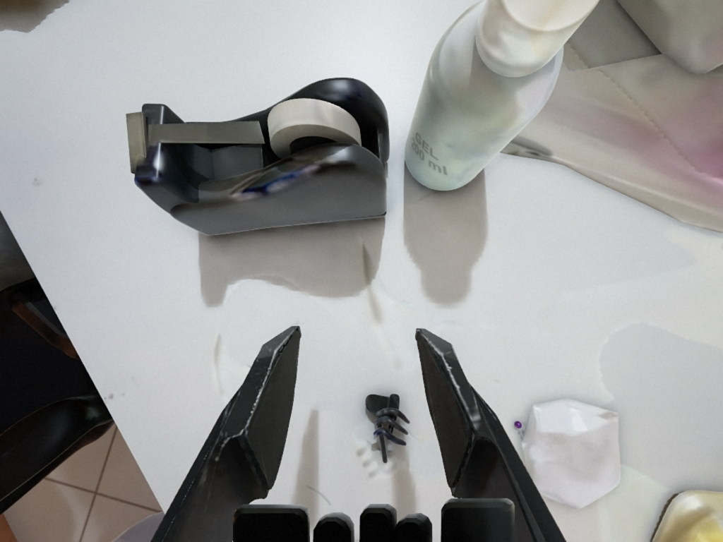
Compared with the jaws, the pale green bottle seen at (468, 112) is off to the right.
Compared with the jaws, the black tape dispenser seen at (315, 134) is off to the left.
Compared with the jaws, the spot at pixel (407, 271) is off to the right.
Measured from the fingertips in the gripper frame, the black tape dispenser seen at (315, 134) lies 0.019 m to the left, 0.079 m up and 0.041 m forward.
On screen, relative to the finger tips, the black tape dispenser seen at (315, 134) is higher.
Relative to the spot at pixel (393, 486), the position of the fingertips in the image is higher.
